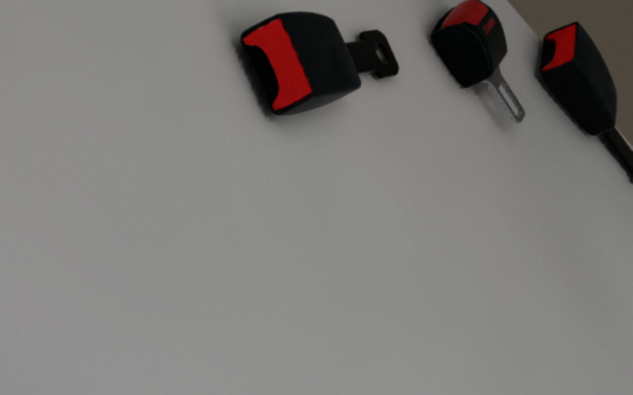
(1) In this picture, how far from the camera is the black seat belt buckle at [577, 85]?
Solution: Close to 109.9 centimeters.
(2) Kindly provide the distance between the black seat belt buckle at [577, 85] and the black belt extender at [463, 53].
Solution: Around 14.4 centimeters, point to point.
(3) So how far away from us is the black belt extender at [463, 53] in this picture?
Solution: 98.9 centimeters, roughly.
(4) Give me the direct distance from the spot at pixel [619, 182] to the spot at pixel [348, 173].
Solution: Roughly 36.1 centimeters in a straight line.
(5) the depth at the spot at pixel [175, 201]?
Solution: 72.8 centimeters or so.
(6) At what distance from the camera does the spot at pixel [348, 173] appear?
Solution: Depth: 85.7 centimeters.
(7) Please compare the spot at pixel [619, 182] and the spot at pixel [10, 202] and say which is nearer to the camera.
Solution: That would be the spot at pixel [10, 202].
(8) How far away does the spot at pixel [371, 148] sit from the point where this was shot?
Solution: Depth: 88.7 centimeters.
